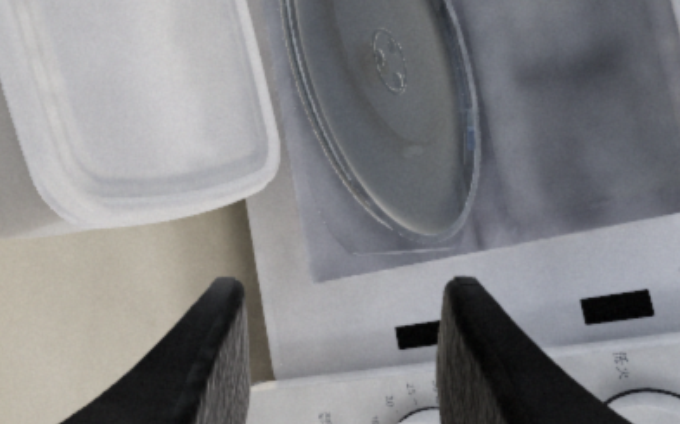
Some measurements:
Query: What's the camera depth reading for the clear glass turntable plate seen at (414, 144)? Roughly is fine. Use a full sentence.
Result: The depth of the clear glass turntable plate seen at (414, 144) is 0.48 meters.
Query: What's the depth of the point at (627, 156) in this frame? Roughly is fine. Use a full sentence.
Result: Along the camera's viewing axis, the point at (627, 156) is 0.52 meters out.
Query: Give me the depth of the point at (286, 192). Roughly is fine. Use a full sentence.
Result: The scene depth at the point at (286, 192) is 0.35 meters.
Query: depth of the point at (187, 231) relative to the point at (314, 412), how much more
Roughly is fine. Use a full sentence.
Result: The depth gap between the point at (314, 412) and the farther point at (187, 231) is 0.05 meters.
